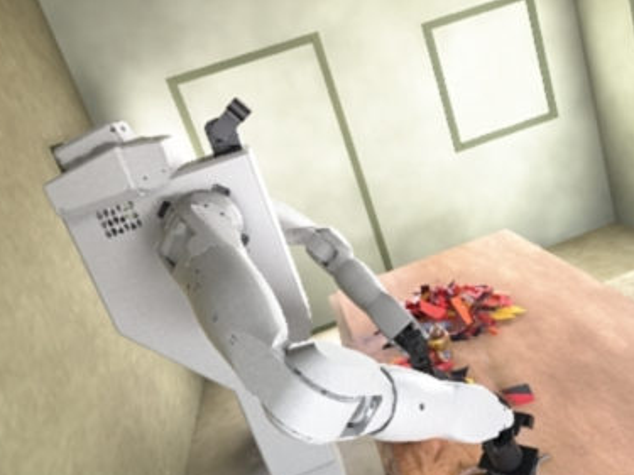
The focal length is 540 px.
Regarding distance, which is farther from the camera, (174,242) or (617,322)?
(617,322)

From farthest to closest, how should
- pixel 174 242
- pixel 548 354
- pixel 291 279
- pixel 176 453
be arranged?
pixel 176 453 > pixel 548 354 > pixel 291 279 > pixel 174 242

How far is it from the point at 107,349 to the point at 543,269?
1974 millimetres

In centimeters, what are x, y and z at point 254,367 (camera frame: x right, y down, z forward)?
(-7.3, 16.0, 68.0)

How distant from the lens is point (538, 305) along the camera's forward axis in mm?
1853

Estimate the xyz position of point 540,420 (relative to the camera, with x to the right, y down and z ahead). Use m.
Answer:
(0.580, 0.469, 1.348)

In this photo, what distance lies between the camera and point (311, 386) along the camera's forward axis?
63.8cm

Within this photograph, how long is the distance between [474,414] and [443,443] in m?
0.609

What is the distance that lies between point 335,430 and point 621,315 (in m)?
1.354

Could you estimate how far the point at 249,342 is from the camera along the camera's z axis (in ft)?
2.276

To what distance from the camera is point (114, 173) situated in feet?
3.423

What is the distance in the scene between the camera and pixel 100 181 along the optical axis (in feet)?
3.433

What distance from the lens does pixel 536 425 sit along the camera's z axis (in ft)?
4.384

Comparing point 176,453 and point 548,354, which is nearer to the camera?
point 548,354

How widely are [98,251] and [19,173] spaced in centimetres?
150.2

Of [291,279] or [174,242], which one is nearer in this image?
[174,242]

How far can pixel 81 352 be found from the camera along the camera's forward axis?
2.361 metres

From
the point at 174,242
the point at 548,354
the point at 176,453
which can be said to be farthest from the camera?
the point at 176,453

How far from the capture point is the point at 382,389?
712 mm

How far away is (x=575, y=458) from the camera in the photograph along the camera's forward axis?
3.928 ft

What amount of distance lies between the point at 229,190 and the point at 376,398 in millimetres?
572

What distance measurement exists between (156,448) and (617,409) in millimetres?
2195

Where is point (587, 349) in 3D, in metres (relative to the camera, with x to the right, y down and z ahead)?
(0.810, 0.332, 1.535)
